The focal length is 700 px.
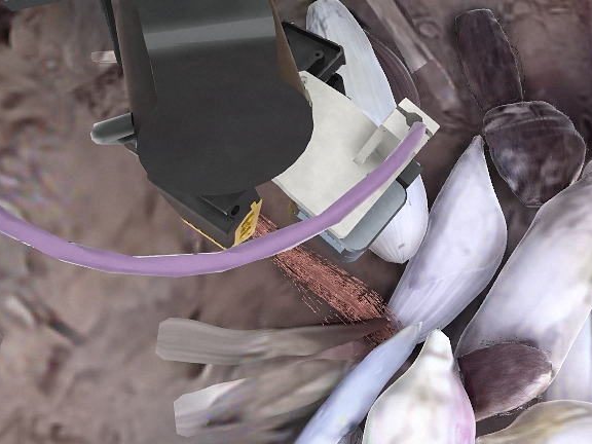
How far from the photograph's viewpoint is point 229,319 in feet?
1.52

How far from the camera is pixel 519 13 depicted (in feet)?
1.79

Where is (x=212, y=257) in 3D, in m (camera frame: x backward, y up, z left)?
(-0.222, -0.011, 0.026)

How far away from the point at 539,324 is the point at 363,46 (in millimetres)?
218

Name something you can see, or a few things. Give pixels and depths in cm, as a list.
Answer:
- broad pale corn ear (548, 310): 39.5 cm
- long pale ear (373, 377): 40.1 cm
- tapering pale ear (465, 230): 45.0 cm

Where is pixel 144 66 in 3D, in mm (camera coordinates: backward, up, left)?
(-215, 47, 46)

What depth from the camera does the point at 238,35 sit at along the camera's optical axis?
0.632 ft

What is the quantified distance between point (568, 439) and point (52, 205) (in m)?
0.35

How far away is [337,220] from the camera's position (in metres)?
0.23

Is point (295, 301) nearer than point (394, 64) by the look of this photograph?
Yes

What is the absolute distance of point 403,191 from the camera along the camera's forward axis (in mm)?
321

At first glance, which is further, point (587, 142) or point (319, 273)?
point (587, 142)

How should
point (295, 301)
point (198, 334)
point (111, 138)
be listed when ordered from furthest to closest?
point (295, 301), point (198, 334), point (111, 138)

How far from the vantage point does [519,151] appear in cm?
46.9

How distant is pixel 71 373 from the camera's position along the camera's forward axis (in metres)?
0.46

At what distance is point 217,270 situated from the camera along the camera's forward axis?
22.5 cm

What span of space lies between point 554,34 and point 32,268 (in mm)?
420

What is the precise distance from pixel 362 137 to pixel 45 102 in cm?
27.5
